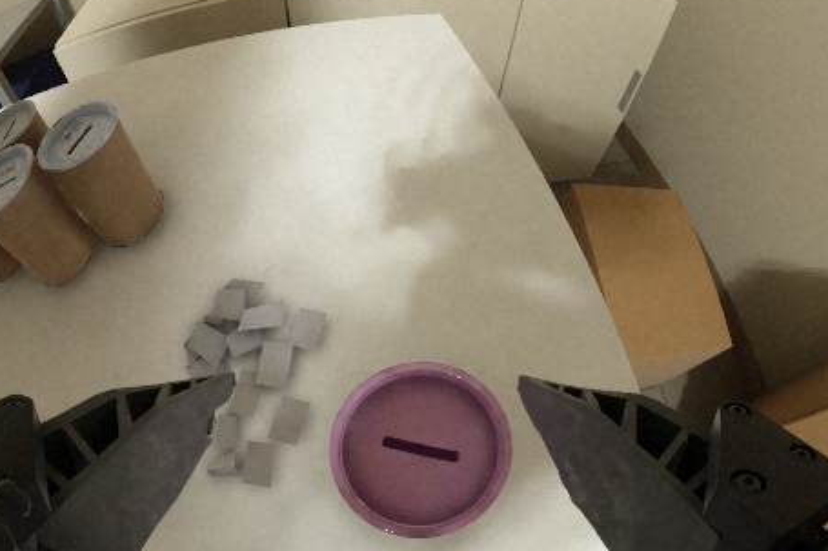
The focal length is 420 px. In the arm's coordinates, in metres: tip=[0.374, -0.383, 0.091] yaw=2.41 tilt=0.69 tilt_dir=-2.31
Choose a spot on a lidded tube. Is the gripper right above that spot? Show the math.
Lidded tube: pixel (44, 251)
Going straight down, the gripper lands at: (375, 415)
Gap right in the picture ≈ -0.262 m
Gap up in the picture ≈ 0.102 m
Picture right, in the arm's axes = (cos(yaw), sin(yaw)) = (cos(2.41), sin(2.41)) = (-0.744, 0.668)
Picture up, in the arm's axes = (-sin(yaw), cos(yaw)) = (-0.668, -0.744)
Move = gap right * picture right + gap up * picture up = -0.262 * (-0.744, 0.668) + 0.102 * (-0.668, -0.744) = (0.127, -0.251) m
Goal = tip + move = (0.374, -0.383) + (0.127, -0.251) = (0.501, -0.634) m
Distance to move = sqrt(0.127^2 + (-0.251)^2) = 0.281 m
Lined up (within 0.02 m)? 0.281 >= 0.02, so no
